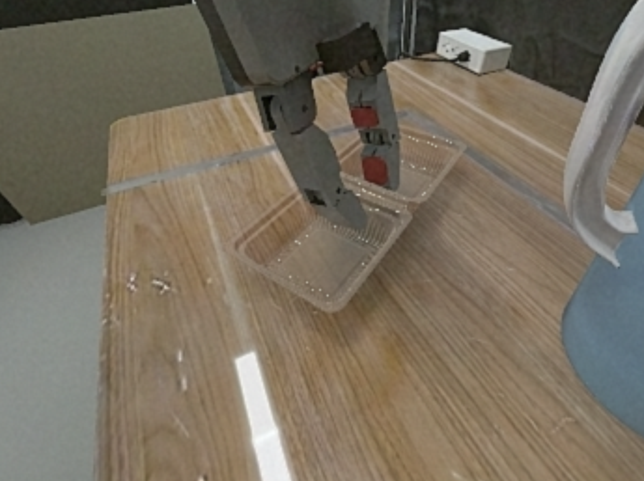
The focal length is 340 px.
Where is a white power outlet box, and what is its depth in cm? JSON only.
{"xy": [488, 54], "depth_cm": 64.7}
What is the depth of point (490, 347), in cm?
27.6
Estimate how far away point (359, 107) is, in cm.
33.7
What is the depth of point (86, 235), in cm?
163.3
